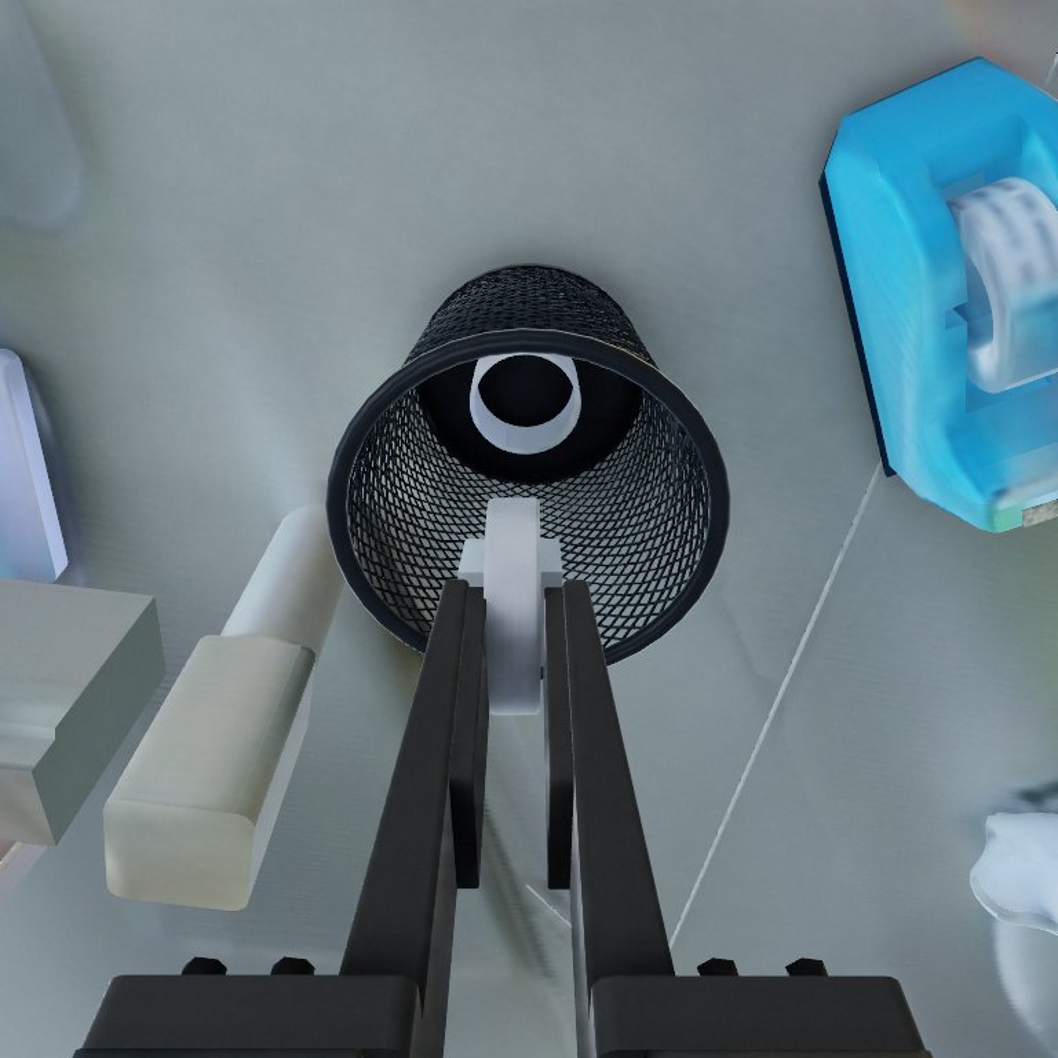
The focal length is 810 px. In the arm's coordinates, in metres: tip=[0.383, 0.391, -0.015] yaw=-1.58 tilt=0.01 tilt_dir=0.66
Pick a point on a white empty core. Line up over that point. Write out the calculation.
White empty core: at (498, 433)
Spot straight below the gripper: (517, 625)
Error right in the picture ≈ -0.009 m
Error up in the picture ≈ -0.022 m (as if seen from straight overhead; perspective puts the point's pixel above the landing spot)
Picture right, in the arm's axes = (cos(yaw), sin(yaw)) = (cos(-1.58), sin(-1.58)) = (-0.009, -1.000)
Picture up, in the arm's axes = (-sin(yaw), cos(yaw)) = (1.000, -0.009)
Move = error right * picture right + error up * picture up = -0.009 * (-0.009, -1.000) + (-0.022) * (1.000, -0.009) = (-0.022, 0.009) m
Goal = tip + move = (0.383, 0.391) + (-0.022, 0.009) = (0.361, 0.400) m
Distance to move = sqrt((-0.022)^2 + 0.009^2) = 0.024 m
Lined up before the move (within 0.02 m)? 0.024 >= 0.02, so no
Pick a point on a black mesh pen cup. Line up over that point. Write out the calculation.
Black mesh pen cup: at (604, 372)
Spot straight below the gripper: (517, 625)
Error right in the picture ≈ 0.026 m
Error up in the picture ≈ -0.006 m (as if seen from straight overhead; perspective puts the point's pixel above the landing spot)
Picture right, in the arm's axes = (cos(yaw), sin(yaw)) = (cos(-1.58), sin(-1.58)) = (-0.009, -1.000)
Picture up, in the arm's axes = (-sin(yaw), cos(yaw)) = (1.000, -0.009)
Move = error right * picture right + error up * picture up = 0.026 * (-0.009, -1.000) + (-0.006) * (1.000, -0.009) = (-0.006, -0.026) m
Goal = tip + move = (0.383, 0.391) + (-0.006, -0.026) = (0.377, 0.365) m
Distance to move = sqrt((-0.006)^2 + (-0.026)^2) = 0.027 m
Lined up before the move (within 0.02 m)? 0.027 >= 0.02, so no
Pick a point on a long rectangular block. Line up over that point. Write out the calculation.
Long rectangular block: at (196, 802)
Spot straight below the gripper: (517, 625)
Error right in the picture ≈ -0.070 m
Error up in the picture ≈ -0.053 m
Picture right, in the arm's axes = (cos(yaw), sin(yaw)) = (cos(-1.58), sin(-1.58)) = (-0.009, -1.000)
Picture up, in the arm's axes = (-sin(yaw), cos(yaw)) = (1.000, -0.009)
Move = error right * picture right + error up * picture up = -0.070 * (-0.009, -1.000) + (-0.053) * (1.000, -0.009) = (-0.052, 0.070) m
Goal = tip + move = (0.383, 0.391) + (-0.052, 0.070) = (0.331, 0.461) m
Distance to move = sqrt((-0.052)^2 + 0.070^2) = 0.087 m
Lined up before the move (within 0.02 m)? 0.087 >= 0.02, so no
